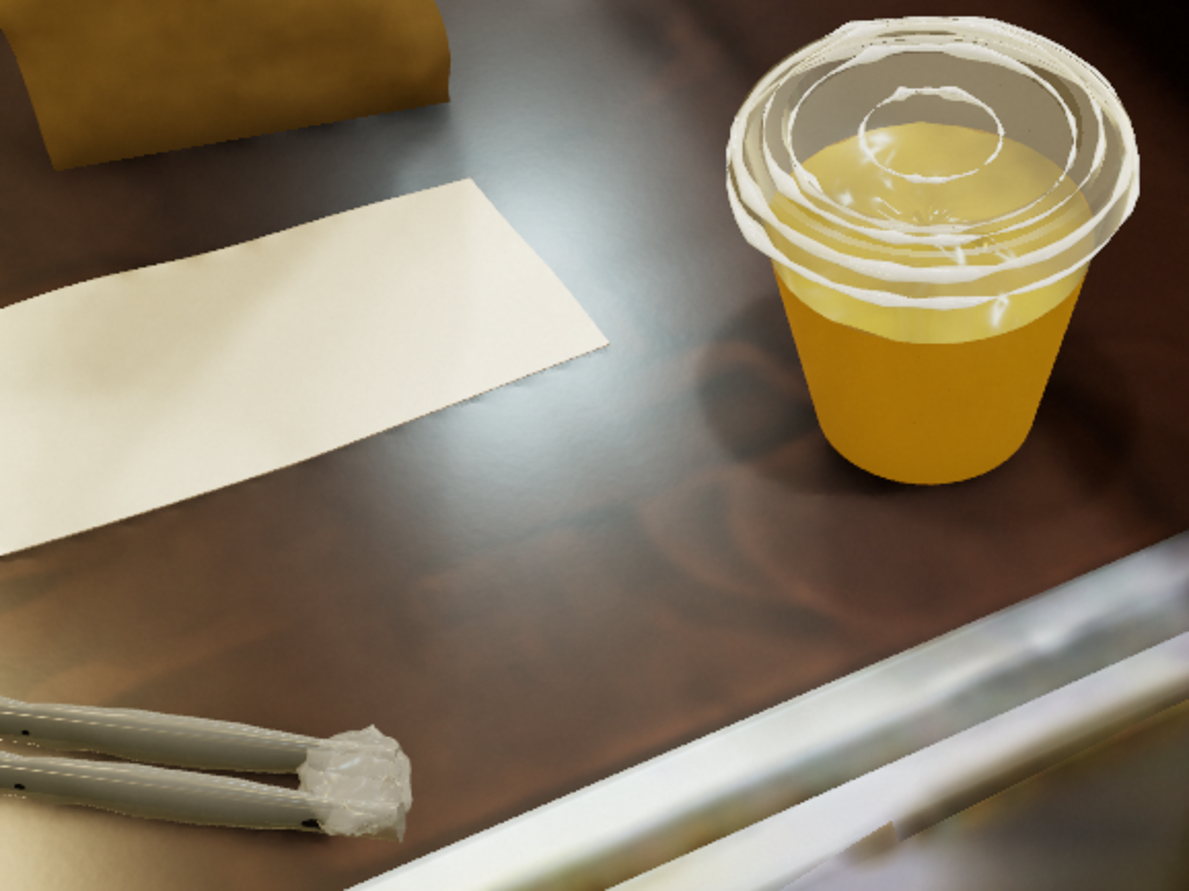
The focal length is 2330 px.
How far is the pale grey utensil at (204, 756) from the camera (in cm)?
47.0
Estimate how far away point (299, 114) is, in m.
0.649
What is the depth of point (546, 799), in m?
0.484
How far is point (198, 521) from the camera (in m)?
0.546
